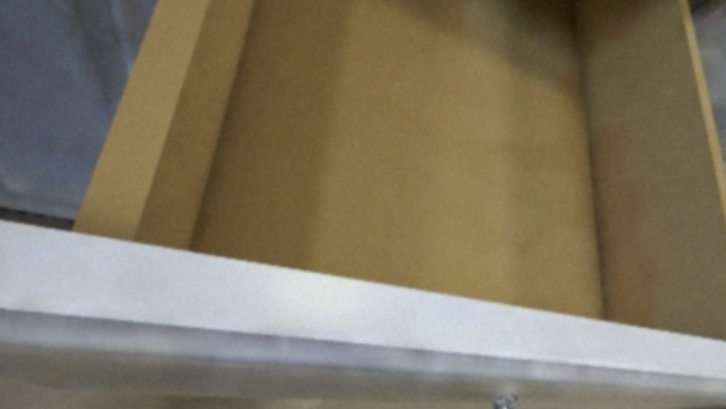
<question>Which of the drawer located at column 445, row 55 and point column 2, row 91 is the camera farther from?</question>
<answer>It would be point column 2, row 91.</answer>
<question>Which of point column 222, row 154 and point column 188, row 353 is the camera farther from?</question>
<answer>It would be point column 222, row 154.</answer>
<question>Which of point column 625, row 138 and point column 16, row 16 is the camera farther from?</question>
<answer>It would be point column 16, row 16.</answer>
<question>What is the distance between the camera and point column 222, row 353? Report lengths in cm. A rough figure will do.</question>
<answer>10 centimeters.</answer>
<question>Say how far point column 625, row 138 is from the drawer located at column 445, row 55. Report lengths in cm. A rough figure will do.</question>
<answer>Looks like 15 centimeters.</answer>
